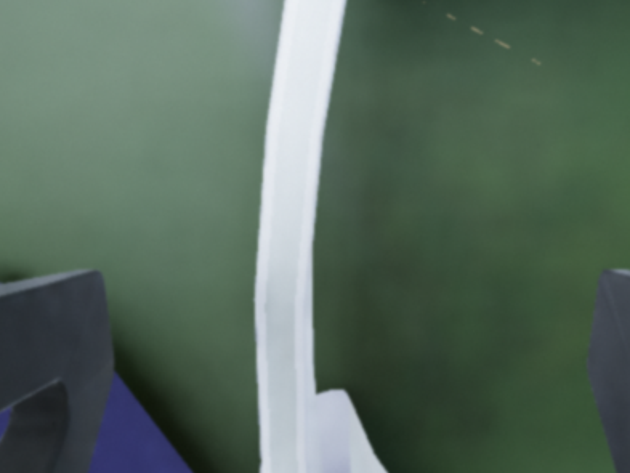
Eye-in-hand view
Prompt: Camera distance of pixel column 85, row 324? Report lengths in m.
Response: About 0.08 metres from the camera.

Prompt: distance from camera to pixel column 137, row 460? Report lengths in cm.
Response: I'd estimate 17 centimetres.

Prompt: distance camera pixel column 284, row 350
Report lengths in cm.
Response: Depth: 12 centimetres.

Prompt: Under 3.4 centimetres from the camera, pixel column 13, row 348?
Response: Nope

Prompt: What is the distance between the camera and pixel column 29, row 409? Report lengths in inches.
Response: It's about 3 inches away.

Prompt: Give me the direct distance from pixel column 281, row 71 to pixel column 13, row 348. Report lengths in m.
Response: It's about 0.05 metres.

